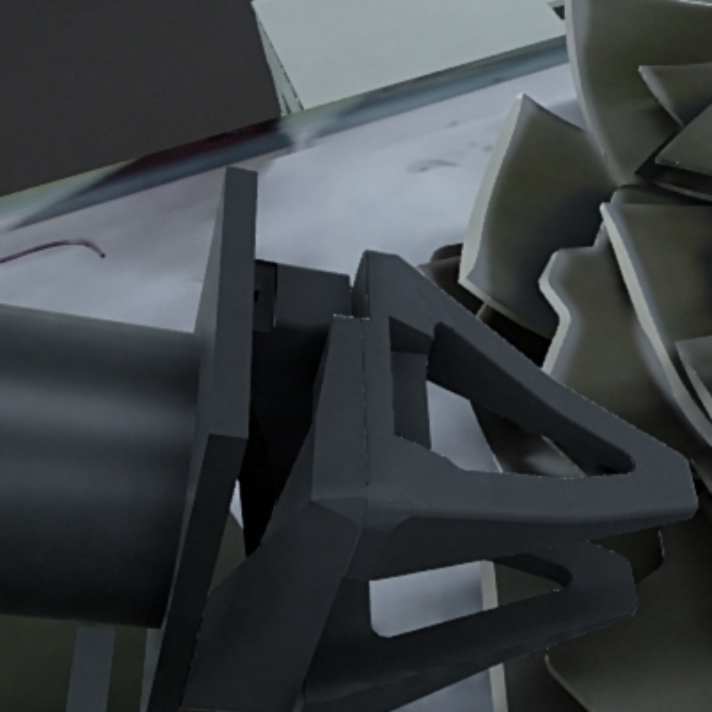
> What's the camera depth reading for the surface at (577, 521)? Measure in centimeters. A rough figure will do.
About 24 cm.
> What's the camera depth reading for the surface at (489, 29)? Measure in centimeters. A rough figure will do.
About 92 cm.
> What's the camera depth reading for the surface at (203, 545)? Measure in centimeters. A rough figure will do.
About 22 cm.
> What's the camera depth reading for the surface at (611, 375)? Measure in centimeters. A rough figure will do.
About 35 cm.
